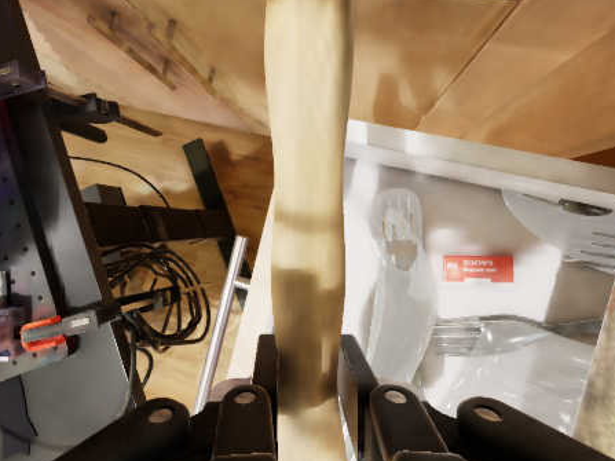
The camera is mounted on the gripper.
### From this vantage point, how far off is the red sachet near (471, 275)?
260 mm.

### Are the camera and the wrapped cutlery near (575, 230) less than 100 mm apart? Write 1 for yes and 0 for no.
0

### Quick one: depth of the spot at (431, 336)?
272 mm.

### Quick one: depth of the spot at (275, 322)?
105 mm.

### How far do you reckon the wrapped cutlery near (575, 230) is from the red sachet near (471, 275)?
82 mm.

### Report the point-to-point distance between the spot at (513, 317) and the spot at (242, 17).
401 mm.

